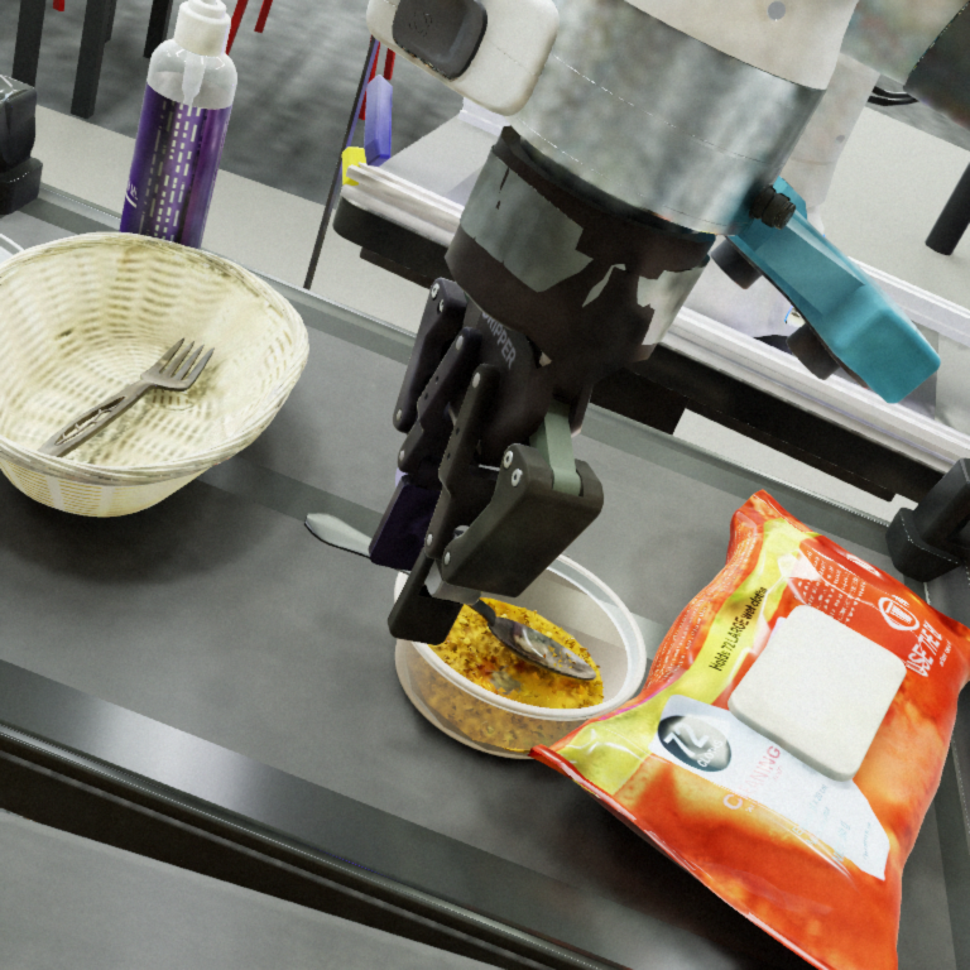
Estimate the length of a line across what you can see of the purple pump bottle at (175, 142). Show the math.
True size ≈ 4.6 cm
Edge pixels: (136, 134), (222, 152)
Size in pixels = sqrt((222 - 136)^2 + (152 - 134)^2) = 88 px
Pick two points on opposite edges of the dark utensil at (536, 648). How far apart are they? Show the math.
True size ≈ 5.6 cm
Edge pixels: (487, 622), (592, 679)
Size in pixels = sqrt((592 - 487)^2 + (679 - 622)^2) = 119 px
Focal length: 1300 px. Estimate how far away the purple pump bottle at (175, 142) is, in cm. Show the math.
Distance = focal length * true size / size in pixels = 1300 * 4.6 / 88 = 68.0 cm
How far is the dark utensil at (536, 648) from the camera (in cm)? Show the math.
Distance = focal length * true size / size in pixels = 1300 * 5.6 / 119 = 61.2 cm
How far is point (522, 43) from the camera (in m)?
0.367
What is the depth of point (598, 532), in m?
0.732
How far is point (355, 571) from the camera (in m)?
0.635
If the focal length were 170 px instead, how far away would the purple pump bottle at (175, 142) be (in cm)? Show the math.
Distance = focal length * true size / size in pixels = 170 * 4.6 / 88 = 8.9 cm
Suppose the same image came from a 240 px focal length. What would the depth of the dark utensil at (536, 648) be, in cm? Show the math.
Distance = focal length * true size / size in pixels = 240 * 5.6 / 119 = 11.3 cm
